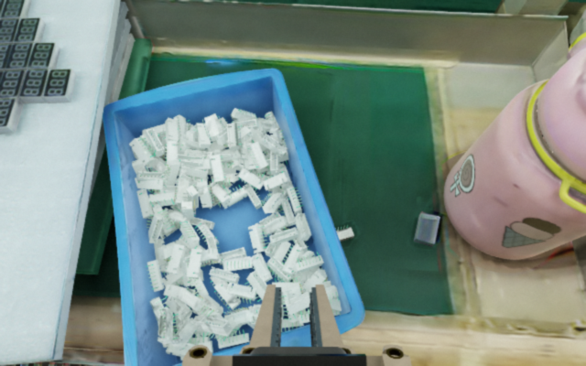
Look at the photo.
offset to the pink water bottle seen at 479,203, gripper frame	right 120 mm, up 35 mm and forward 66 mm
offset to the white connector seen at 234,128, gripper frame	left 45 mm, up 80 mm and forward 116 mm
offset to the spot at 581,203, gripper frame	right 145 mm, up 51 mm and forward 11 mm
